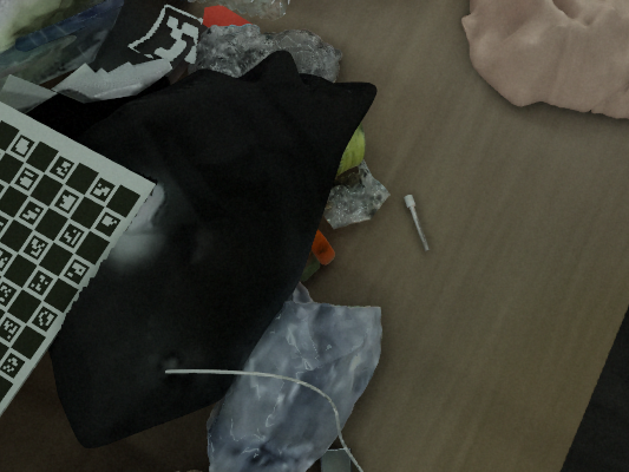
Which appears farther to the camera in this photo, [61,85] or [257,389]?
[61,85]

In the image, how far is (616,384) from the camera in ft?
4.901

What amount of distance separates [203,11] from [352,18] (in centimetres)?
14.8

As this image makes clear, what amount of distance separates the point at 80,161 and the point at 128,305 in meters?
0.126

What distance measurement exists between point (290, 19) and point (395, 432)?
0.412 m

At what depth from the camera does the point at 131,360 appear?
650 mm

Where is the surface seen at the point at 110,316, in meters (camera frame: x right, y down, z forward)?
(-0.150, 0.060, 0.664)

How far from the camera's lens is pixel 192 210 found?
2.212ft

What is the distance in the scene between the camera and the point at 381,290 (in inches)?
32.40

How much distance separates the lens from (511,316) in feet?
2.675

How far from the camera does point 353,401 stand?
757 millimetres

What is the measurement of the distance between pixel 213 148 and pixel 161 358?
0.168 m

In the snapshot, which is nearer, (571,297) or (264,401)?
(264,401)

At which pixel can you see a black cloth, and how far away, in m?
[214, 135], 0.711 m

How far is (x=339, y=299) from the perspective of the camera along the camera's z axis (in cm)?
82.1

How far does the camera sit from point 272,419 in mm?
702

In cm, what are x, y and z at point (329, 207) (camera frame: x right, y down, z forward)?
(1.4, -2.6, 81.6)
